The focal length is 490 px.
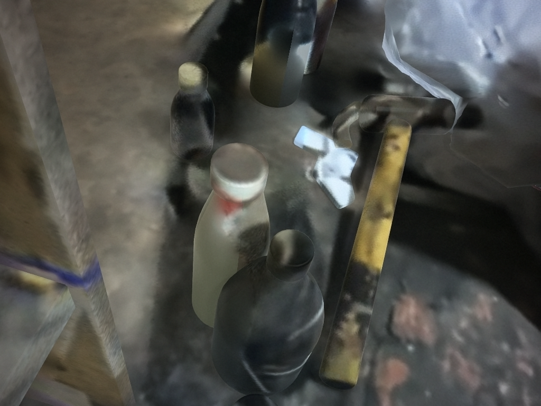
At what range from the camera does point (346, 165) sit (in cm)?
48.2

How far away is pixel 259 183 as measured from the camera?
9.84 inches

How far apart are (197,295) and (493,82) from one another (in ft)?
1.06

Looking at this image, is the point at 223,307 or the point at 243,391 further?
the point at 243,391

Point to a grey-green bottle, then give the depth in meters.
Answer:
(244,239), 0.278 meters

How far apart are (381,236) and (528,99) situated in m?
0.19

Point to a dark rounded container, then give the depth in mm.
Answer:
(258, 336), 275 mm

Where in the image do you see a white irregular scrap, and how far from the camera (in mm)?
(341, 194), 459 mm

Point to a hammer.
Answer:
[378, 114]

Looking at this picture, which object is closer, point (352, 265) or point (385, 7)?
point (352, 265)

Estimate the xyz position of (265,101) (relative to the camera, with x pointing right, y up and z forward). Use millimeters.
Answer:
(-5, 108, 519)

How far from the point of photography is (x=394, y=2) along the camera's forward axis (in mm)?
491

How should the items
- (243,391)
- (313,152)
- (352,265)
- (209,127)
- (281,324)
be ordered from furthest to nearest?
(313,152) > (209,127) > (352,265) > (243,391) > (281,324)

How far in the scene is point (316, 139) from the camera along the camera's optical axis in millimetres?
498

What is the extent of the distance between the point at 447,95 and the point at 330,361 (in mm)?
324

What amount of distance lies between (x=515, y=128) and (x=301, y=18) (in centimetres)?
21.7

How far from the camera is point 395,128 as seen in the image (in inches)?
19.13

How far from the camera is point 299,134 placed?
1.640 feet

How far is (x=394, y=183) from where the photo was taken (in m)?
0.45

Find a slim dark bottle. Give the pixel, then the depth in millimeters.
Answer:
(185, 109), 418 millimeters

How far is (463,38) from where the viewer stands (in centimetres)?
45.6

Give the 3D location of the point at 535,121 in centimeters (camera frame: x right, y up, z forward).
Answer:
(23.0, 7.1, 42.4)
